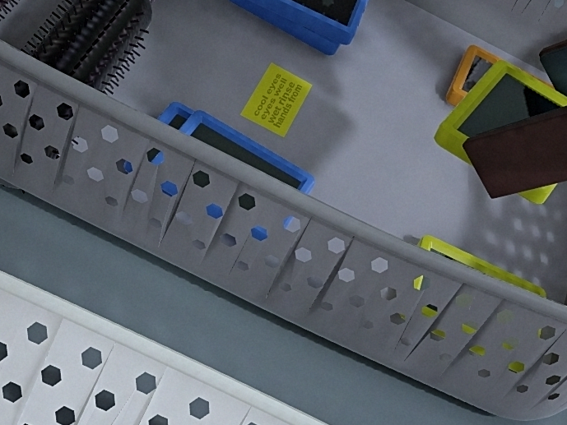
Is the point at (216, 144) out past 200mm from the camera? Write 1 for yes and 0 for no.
1
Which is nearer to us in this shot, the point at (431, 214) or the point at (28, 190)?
point at (28, 190)
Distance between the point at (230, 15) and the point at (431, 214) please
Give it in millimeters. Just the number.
124
